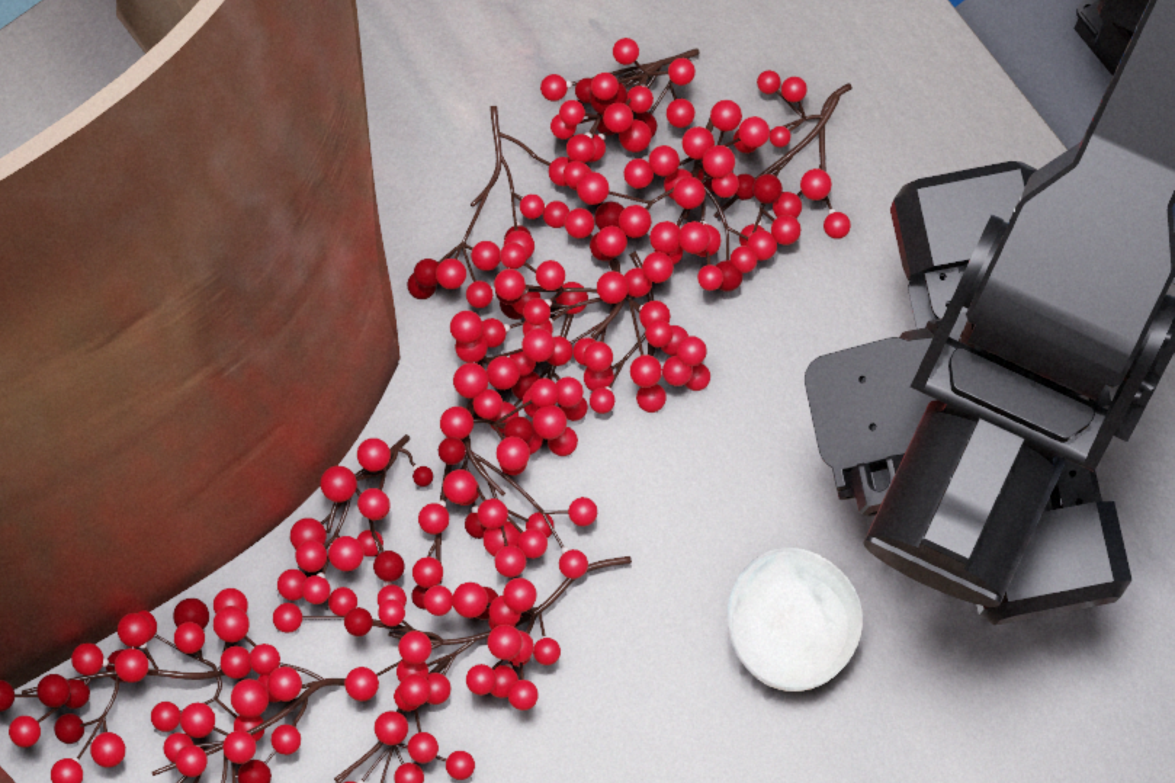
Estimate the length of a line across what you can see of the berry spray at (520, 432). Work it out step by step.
Physical size ~ 10.8 cm
Edges: (498, 572), (538, 328)
Size in the image = sqrt((538 - 498)**2 + (572 - 328)**2) = 247 px
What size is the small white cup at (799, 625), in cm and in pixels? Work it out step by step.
Physical size ~ 6.1 cm
Edges: (743, 569), (842, 668)
Size in the image = sqrt((842 - 743)**2 + (668 - 569)**2) = 140 px
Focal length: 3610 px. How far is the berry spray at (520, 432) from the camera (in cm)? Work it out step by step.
Depth = focal length * physical size / size in the image = 3610 * 10.8 / 247 = 157.8 cm
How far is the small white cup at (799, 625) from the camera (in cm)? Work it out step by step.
Depth = focal length * physical size / size in the image = 3610 * 6.1 / 140 = 157.3 cm
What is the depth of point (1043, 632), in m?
1.60
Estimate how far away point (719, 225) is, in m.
1.64
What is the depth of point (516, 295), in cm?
158.5
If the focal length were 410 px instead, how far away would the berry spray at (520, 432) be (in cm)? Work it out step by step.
Depth = focal length * physical size / size in the image = 410 * 10.8 / 247 = 17.9 cm
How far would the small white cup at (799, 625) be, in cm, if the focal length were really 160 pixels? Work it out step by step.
Depth = focal length * physical size / size in the image = 160 * 6.1 / 140 = 7.0 cm
